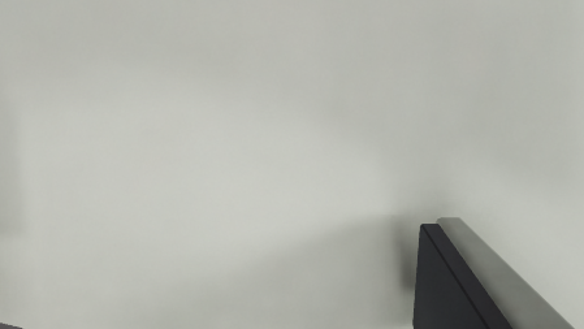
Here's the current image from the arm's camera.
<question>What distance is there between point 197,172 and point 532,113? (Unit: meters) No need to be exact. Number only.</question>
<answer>0.06</answer>
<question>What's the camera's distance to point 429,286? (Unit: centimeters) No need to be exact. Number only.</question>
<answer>11</answer>
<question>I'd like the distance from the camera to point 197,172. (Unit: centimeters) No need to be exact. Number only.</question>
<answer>13</answer>
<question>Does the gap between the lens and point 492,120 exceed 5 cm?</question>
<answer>yep</answer>
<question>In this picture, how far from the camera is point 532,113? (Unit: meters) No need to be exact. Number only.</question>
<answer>0.12</answer>
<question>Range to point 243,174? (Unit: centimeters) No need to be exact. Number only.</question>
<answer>13</answer>
